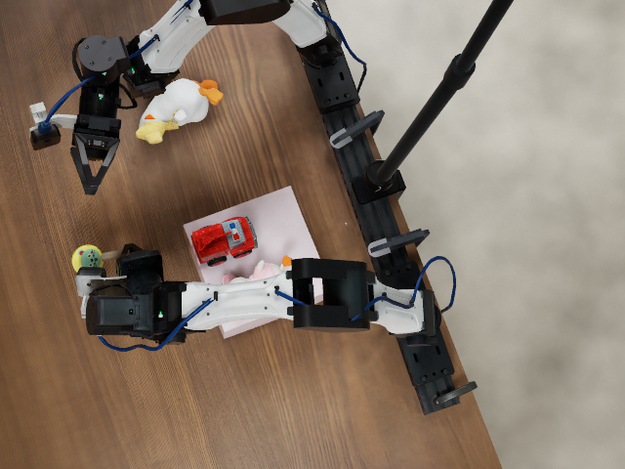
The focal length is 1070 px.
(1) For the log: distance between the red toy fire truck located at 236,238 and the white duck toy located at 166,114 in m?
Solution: 0.29 m
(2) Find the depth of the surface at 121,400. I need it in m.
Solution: 1.76 m
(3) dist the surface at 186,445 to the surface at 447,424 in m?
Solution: 0.44 m
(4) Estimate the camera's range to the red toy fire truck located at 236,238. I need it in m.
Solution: 1.66 m
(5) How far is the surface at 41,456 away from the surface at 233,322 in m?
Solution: 0.38 m
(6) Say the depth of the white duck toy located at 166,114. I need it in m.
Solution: 1.81 m
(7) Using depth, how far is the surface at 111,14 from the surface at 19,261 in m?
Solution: 0.47 m
